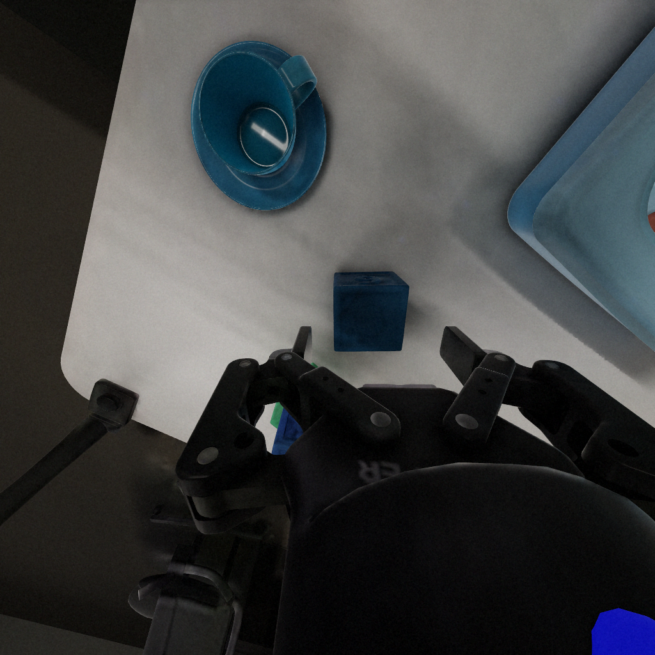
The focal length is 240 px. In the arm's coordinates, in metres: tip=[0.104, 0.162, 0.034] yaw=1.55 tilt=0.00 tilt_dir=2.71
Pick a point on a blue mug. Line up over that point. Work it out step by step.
Blue mug: at (254, 116)
Spot straight below the gripper: (370, 322)
Offset right in the picture ≈ -0.085 m
Offset up in the picture ≈ 0.141 m
Picture right, in the arm's axes = (cos(yaw), sin(yaw)) = (cos(1.55), sin(1.55)) = (0.021, 1.000)
Picture up, in the arm's axes = (-sin(yaw), cos(yaw)) = (-1.000, 0.021)
Move = offset right * picture right + offset up * picture up = -0.085 * (0.021, 1.000) + 0.141 * (-1.000, 0.021) = (-0.143, -0.082) m
Target = tip + move = (0.104, 0.162) + (-0.143, -0.082) = (-0.039, 0.080) m
Length of the move = sqrt((-0.143)^2 + (-0.082)^2) = 0.165 m
Lined up before the move (within 0.02 m)? 0.165 >= 0.02, so no
